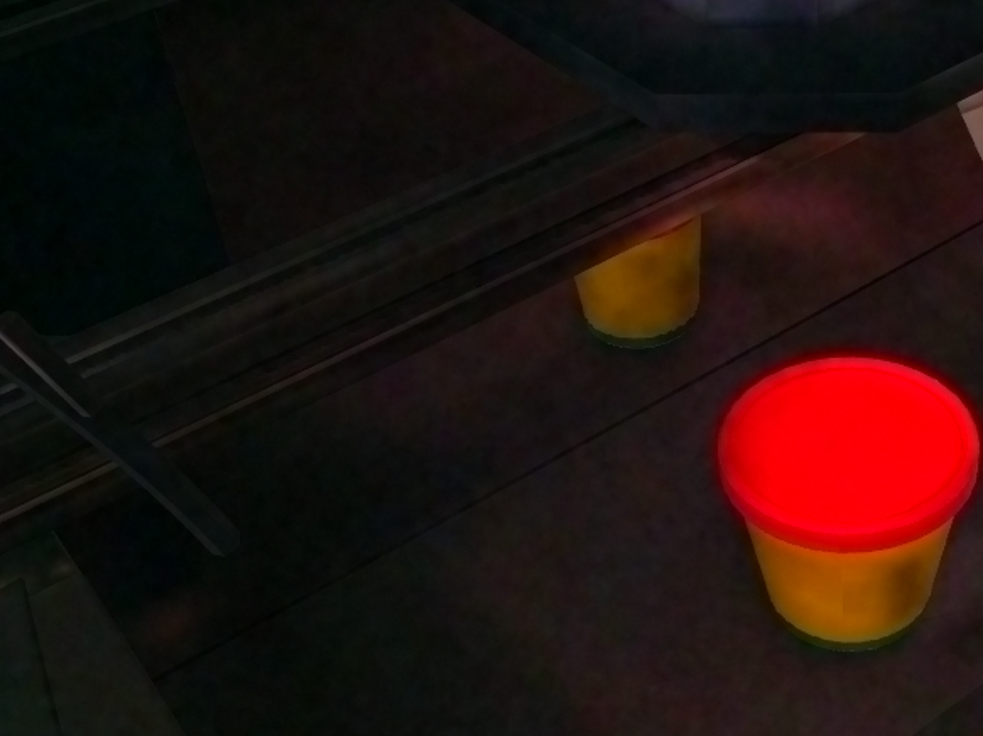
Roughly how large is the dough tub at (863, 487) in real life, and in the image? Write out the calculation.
Physical span ≈ 8.0 cm
Edge pixels: (782, 622), (884, 361)
Span in pixels = sqrt((884 - 782)^2 + (622 - 361)^2) = 280 px
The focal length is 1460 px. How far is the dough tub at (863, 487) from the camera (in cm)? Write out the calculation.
Distance from the camera = focal length * physical span / span in pixels = 1460 * 8.0 / 280 = 41.7 cm
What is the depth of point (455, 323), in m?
0.26
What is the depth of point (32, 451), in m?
0.22
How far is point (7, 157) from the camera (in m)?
0.41
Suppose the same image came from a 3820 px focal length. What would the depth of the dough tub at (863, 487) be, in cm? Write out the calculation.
Distance from the camera = focal length * physical span / span in pixels = 3820 * 8.0 / 280 = 109.1 cm
